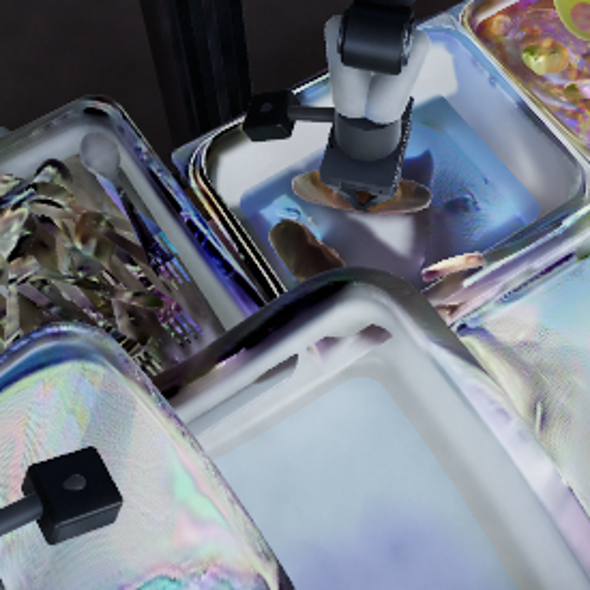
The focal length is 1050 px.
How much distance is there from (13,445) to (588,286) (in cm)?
48.0

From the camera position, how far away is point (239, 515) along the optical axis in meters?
0.72

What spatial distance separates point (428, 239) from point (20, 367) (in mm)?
405

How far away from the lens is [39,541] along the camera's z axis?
716 mm

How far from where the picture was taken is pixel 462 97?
3.501ft

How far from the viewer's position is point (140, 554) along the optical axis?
0.71 metres

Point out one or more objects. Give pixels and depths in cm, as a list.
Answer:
- rectangular food tray [578,232]: 92.6 cm

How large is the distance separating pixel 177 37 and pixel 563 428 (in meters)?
0.71

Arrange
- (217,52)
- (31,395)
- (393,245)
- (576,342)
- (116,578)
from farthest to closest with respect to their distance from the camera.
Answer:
(217,52) → (393,245) → (576,342) → (31,395) → (116,578)

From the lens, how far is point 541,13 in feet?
3.51

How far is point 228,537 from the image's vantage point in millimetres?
712

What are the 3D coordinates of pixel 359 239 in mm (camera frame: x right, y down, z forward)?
(62, -53, 1003)

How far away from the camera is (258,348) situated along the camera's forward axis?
853 millimetres

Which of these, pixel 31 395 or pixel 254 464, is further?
pixel 254 464

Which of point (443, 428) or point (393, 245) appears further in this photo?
point (393, 245)

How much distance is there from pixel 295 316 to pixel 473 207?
260 millimetres

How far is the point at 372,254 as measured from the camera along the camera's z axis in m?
0.99

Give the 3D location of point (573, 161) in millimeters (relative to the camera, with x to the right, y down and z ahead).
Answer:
(262, -124, 963)
